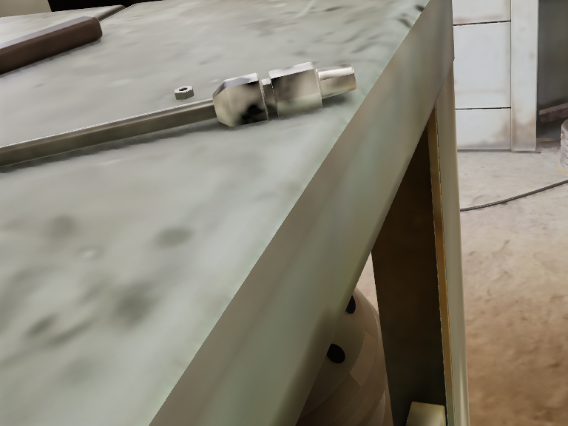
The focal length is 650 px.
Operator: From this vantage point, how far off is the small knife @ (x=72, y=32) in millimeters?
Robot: roughly 308 mm
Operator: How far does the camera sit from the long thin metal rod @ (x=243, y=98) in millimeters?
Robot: roughly 187 mm
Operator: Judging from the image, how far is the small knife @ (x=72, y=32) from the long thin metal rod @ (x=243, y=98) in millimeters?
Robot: roughly 159 mm
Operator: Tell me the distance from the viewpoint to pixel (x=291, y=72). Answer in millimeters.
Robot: roughly 189 mm
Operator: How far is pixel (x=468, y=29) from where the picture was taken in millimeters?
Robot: roughly 1817 mm
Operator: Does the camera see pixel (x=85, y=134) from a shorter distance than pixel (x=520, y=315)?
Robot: yes
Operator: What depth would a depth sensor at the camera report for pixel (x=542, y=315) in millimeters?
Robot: roughly 1339 mm
